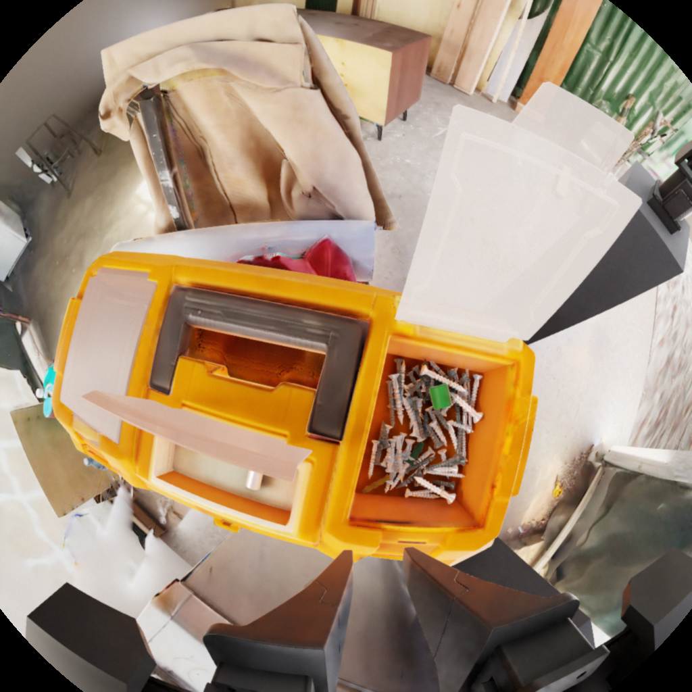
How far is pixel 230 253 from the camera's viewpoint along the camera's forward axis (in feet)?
1.16

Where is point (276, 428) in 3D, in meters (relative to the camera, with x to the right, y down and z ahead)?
(-0.045, 0.053, 0.185)

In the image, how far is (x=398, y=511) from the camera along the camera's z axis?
0.631 ft

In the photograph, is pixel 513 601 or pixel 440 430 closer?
pixel 513 601

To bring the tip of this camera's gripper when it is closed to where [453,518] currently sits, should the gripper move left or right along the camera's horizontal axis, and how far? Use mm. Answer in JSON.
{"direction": "right", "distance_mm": 63}

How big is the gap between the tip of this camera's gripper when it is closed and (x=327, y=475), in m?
0.07

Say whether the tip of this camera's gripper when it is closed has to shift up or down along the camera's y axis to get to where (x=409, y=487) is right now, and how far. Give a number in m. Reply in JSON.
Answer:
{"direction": "down", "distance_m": 0.024}

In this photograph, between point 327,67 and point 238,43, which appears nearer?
point 238,43

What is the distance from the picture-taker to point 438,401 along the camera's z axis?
8.37 inches

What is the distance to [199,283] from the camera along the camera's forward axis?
203 millimetres

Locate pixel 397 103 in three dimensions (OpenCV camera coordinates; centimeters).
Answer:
(24.2, -113.2, 106.4)

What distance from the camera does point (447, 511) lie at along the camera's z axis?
0.641 feet

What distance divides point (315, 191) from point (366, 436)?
0.28 m

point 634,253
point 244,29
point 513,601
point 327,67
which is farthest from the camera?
point 634,253

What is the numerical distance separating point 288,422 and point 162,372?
0.10 m

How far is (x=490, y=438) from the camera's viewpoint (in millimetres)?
196

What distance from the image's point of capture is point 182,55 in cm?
14.1

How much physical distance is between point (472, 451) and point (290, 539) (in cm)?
15.8

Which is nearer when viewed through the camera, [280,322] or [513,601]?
[513,601]

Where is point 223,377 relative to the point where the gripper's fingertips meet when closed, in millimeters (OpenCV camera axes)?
(-98, -70, 83)

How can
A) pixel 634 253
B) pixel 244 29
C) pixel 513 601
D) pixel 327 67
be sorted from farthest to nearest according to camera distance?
pixel 634 253, pixel 327 67, pixel 244 29, pixel 513 601

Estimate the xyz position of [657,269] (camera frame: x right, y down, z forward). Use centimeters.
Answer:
(43.3, -10.5, 24.3)

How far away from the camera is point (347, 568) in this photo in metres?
0.09

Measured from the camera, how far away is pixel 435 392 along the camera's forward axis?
0.21m

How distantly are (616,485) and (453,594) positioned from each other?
1.41 m

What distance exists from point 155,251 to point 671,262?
28.23 inches

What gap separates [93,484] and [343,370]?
4.406 ft
